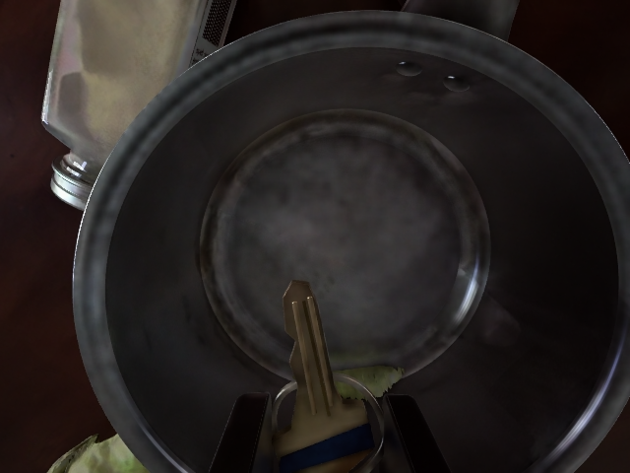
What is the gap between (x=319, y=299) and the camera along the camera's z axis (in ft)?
0.556

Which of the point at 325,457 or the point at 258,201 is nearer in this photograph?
the point at 325,457

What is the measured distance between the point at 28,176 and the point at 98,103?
88mm

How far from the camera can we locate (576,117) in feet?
0.259

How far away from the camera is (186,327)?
13.8cm

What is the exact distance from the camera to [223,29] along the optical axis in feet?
0.453

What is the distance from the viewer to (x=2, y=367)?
211 millimetres

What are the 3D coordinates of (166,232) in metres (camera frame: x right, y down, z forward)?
(-0.053, -0.002, 0.122)

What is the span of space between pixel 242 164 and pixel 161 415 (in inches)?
4.02

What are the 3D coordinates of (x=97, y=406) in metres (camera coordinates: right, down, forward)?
(-0.140, 0.110, 0.219)

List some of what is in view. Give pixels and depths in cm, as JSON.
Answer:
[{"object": "key", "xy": [334, 436], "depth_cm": 7.2}]

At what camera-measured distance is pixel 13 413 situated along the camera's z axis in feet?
0.732

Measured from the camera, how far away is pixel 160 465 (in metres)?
0.102

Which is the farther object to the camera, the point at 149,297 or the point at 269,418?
the point at 149,297

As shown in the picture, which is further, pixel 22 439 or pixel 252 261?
pixel 22 439

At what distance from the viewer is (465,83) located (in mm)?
88

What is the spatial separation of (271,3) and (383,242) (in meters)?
0.115

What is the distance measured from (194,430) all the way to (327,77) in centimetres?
12.3
